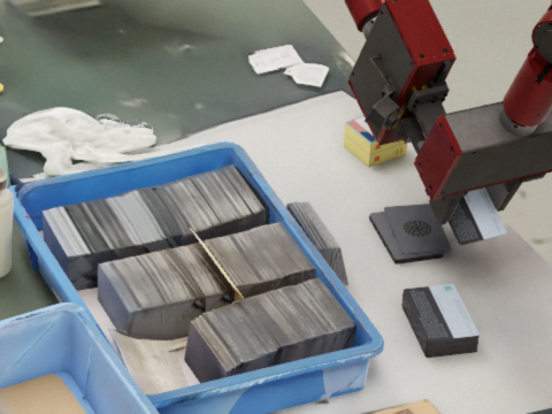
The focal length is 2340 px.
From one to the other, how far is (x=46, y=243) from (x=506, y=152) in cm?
50.3

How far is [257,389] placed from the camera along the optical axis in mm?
2193

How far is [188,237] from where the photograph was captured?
2362mm

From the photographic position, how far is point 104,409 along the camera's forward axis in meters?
2.175

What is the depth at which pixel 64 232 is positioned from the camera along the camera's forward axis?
7.722ft

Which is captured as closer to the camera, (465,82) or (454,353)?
(454,353)

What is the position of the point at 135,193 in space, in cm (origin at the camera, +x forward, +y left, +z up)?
(241.2, 14.5, 1.4)

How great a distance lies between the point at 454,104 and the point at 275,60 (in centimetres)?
143.1

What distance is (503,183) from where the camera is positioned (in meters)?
2.245

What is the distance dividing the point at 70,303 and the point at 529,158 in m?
0.455

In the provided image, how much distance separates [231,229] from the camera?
7.828ft

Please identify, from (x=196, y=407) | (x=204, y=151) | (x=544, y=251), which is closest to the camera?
(x=196, y=407)

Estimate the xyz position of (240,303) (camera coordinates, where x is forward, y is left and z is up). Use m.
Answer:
(2.270, 0.034, -0.093)

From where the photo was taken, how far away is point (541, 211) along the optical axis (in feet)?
12.733

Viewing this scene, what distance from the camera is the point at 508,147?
217.7 cm

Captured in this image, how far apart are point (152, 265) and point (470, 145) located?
14.13 inches

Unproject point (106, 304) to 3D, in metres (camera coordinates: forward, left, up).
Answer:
(2.313, 0.168, -0.096)

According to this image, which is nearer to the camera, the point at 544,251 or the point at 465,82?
the point at 544,251

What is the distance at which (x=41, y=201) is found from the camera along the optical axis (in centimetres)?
241.4

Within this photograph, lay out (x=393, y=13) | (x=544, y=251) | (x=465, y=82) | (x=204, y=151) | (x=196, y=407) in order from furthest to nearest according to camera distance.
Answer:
(x=465, y=82)
(x=544, y=251)
(x=204, y=151)
(x=393, y=13)
(x=196, y=407)

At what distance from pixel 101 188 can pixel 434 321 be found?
381mm

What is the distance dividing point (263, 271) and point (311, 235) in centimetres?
8.1
